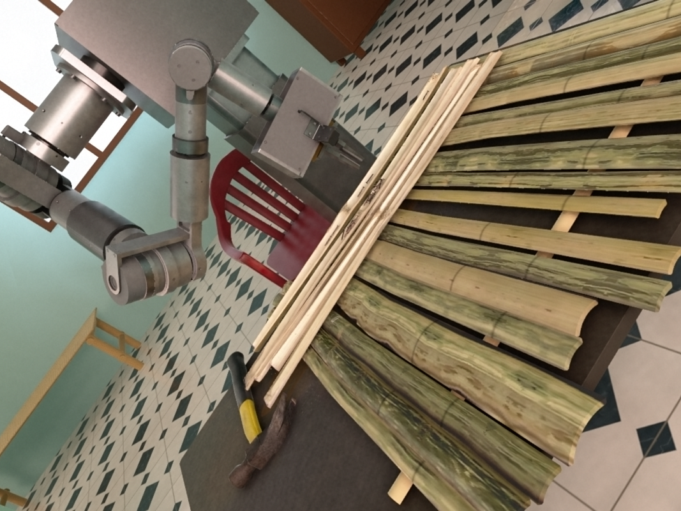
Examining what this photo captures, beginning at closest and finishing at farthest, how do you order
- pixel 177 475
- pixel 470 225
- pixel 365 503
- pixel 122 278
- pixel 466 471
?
pixel 466 471
pixel 365 503
pixel 470 225
pixel 122 278
pixel 177 475

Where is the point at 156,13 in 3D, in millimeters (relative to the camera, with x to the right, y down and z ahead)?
(-338, -445, 1006)

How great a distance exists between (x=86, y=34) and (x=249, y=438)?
2.445ft

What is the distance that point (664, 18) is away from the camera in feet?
2.012

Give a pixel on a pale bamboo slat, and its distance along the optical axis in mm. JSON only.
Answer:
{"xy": [261, 358], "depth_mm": 886}

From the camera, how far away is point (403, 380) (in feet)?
1.905

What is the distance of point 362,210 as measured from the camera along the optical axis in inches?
36.22

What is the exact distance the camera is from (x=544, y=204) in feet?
1.909

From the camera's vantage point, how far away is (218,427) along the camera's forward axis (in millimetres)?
925

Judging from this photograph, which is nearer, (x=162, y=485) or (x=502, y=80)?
(x=502, y=80)

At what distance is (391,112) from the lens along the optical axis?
2.754 meters

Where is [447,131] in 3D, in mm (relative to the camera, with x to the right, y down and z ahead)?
(164, -190, 840)

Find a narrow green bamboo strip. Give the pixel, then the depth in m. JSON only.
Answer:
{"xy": [487, 198], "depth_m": 0.670}

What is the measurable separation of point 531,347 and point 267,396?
0.428m

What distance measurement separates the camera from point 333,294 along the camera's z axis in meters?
0.813

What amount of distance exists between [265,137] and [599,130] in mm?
468

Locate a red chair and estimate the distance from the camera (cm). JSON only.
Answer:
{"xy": [295, 245], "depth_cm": 186.6}

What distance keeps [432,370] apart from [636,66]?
39.4 centimetres

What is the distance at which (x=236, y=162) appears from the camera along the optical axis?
1964mm

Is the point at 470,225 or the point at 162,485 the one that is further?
the point at 162,485
